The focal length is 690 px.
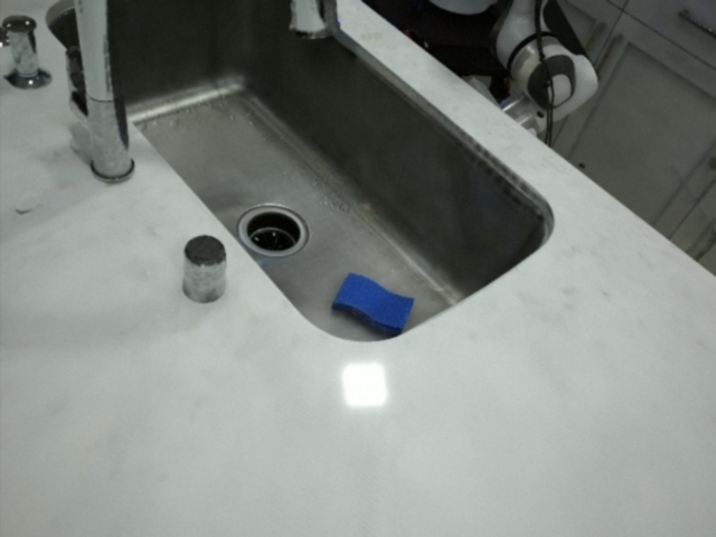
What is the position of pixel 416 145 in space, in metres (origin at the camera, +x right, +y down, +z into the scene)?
(0.093, -0.194, 1.091)

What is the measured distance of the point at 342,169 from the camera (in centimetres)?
123.7

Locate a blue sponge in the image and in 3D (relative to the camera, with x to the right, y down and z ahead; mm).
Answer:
[375, 313], at (26, 68, 1030)

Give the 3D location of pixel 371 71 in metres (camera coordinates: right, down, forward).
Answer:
(0.022, -0.317, 1.105)

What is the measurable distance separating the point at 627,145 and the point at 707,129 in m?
0.250

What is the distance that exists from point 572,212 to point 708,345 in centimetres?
24.0

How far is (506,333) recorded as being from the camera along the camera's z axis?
0.775 metres

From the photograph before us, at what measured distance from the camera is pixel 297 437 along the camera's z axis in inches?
25.36

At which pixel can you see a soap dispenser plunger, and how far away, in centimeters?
(16, 31), 83.0 centimeters

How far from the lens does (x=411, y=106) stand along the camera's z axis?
106.9 centimetres

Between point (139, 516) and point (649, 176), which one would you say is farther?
point (649, 176)

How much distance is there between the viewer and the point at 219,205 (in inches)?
45.55

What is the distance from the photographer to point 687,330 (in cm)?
83.3

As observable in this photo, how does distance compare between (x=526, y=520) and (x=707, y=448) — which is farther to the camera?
(x=707, y=448)

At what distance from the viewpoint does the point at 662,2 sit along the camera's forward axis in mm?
1845

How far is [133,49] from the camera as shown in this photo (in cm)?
117.8

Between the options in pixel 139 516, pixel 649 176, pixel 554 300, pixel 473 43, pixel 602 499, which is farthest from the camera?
pixel 649 176

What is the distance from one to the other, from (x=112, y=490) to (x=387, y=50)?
2.619 ft

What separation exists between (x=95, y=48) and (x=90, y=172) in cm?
17.8
